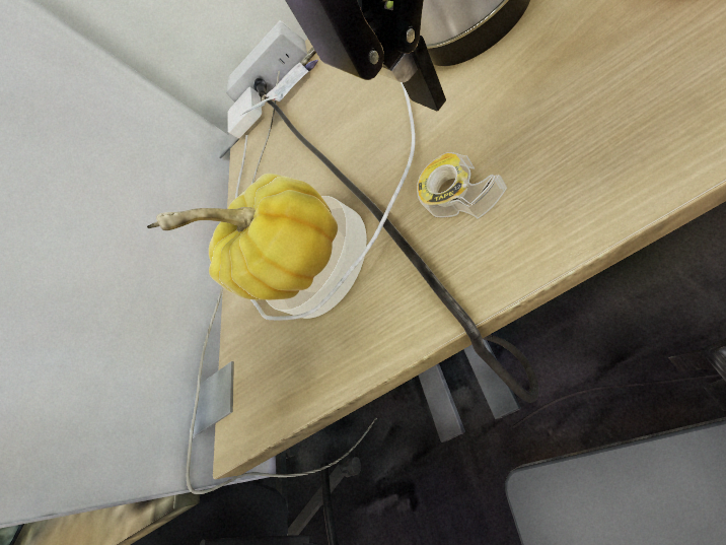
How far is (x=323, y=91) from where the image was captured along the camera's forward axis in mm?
514

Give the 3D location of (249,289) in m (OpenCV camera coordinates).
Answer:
(-0.086, 0.011, 0.280)

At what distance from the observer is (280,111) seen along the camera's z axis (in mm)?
559

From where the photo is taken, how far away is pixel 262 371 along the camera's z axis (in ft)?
1.183

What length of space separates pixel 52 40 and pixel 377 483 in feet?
4.382

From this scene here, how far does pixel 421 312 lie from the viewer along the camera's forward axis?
0.815ft

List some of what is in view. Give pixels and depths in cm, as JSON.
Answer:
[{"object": "black cable", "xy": [442, 291], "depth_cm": 22.2}, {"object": "small tape dispenser", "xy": [488, 197], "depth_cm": 22.3}]

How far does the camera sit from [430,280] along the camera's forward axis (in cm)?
22.9

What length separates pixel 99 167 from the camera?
0.498 m

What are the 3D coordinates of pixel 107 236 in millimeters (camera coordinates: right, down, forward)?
(-311, -51, 454)

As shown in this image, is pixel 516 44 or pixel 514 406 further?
pixel 514 406

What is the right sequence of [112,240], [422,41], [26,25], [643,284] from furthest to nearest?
1. [643,284]
2. [26,25]
3. [112,240]
4. [422,41]

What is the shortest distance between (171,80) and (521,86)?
838mm

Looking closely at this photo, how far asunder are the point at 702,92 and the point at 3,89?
73.5 cm

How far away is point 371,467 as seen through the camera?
3.745 ft

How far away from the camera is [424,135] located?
1.037ft

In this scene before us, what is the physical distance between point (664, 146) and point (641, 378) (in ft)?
2.706

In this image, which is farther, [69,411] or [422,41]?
[69,411]
